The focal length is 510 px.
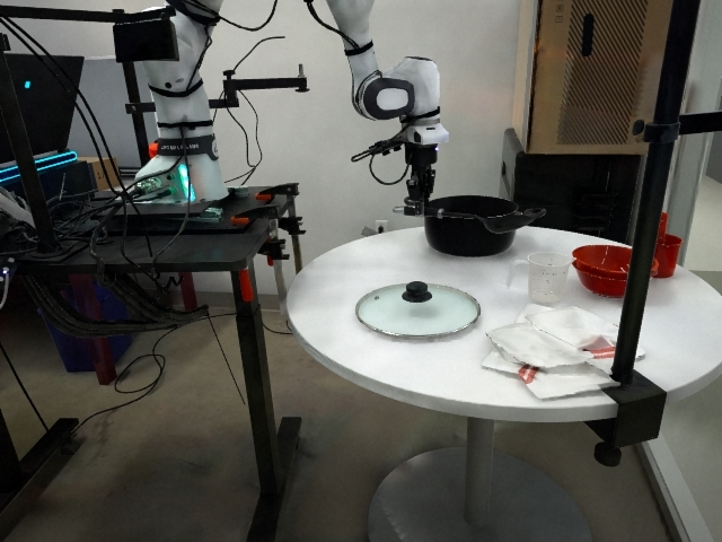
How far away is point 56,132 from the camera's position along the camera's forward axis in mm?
1274

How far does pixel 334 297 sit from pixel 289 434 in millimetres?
756

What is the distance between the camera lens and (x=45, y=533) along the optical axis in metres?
1.462

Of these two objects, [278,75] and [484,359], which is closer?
[484,359]

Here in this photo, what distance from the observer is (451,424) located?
5.998 feet

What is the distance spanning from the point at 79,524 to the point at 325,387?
3.039 ft

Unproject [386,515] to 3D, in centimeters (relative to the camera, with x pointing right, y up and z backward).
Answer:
(7.1, -68.6, -144.5)

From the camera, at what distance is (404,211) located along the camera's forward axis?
125.9cm

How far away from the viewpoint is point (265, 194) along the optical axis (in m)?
1.260

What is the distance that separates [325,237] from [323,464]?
46.43 inches

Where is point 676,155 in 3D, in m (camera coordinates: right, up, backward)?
(0.880, 0.323, -1.436)

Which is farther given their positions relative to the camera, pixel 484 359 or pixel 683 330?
pixel 683 330

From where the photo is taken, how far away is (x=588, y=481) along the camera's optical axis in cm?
155.3

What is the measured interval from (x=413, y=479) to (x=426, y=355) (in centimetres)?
84.5

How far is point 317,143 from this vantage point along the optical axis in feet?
7.793

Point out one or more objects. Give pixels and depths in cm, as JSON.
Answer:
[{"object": "white towel", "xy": [551, 351], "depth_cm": 80.8}, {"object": "clear plastic cup", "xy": [553, 268], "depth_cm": 99.9}, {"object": "red bowl", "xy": [613, 291], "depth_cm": 102.9}, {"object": "glass pot lid", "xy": [426, 306], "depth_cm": 98.0}]

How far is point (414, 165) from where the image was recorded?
117.9cm

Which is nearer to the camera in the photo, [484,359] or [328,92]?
[484,359]
